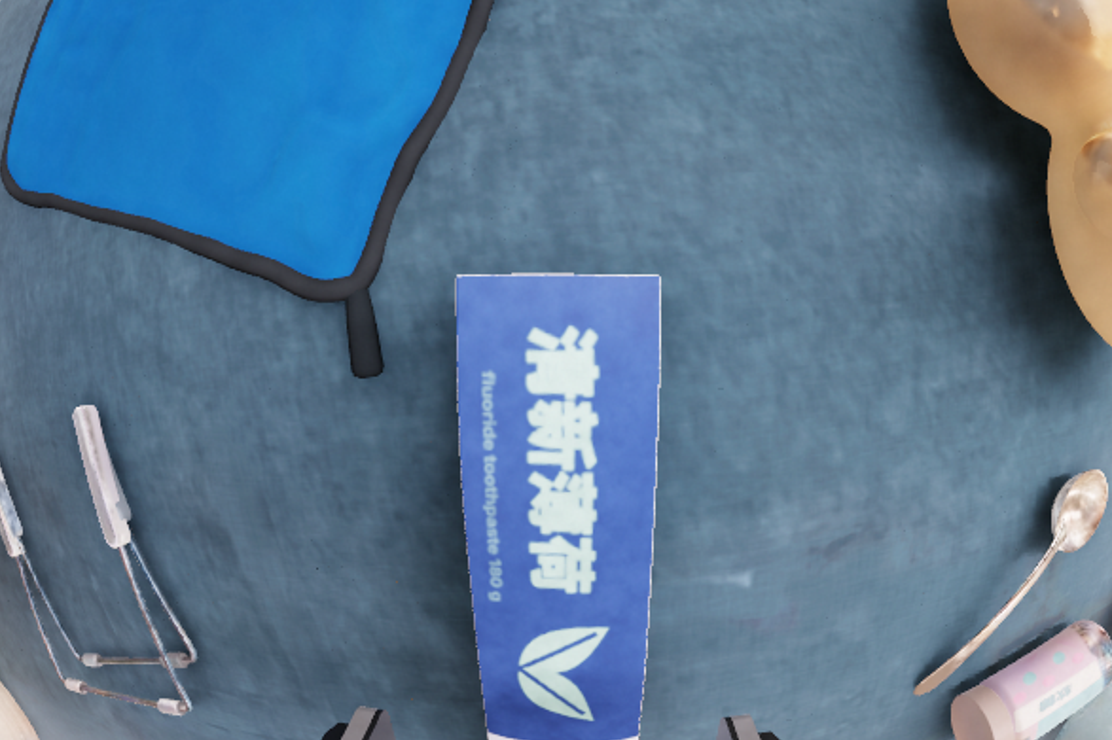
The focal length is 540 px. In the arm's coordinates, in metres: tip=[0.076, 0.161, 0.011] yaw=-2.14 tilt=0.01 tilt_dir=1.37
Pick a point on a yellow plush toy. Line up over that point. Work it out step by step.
Yellow plush toy: at (1052, 8)
Going straight down, the gripper lands at: (559, 654)
Error right in the image ≈ 0.160 m
Error up in the image ≈ 0.210 m
Image right, in the arm's axes = (cos(yaw), sin(yaw)) = (cos(-2.14), sin(-2.14)) = (-0.539, -0.842)
Image up, in the arm's axes = (-sin(yaw), cos(yaw)) = (0.842, -0.539)
Move = error right × image right + error up × image up = 0.160 × (-0.539, -0.842) + 0.210 × (0.842, -0.539) = (0.091, -0.248) m
New position = tip + move = (0.076, 0.161) + (0.091, -0.248) = (0.167, -0.087) m
Distance to move = √(0.091² + (-0.248)²) = 0.264 m
Lined up already (within 0.02 m)? 0.264 ≥ 0.02, so no
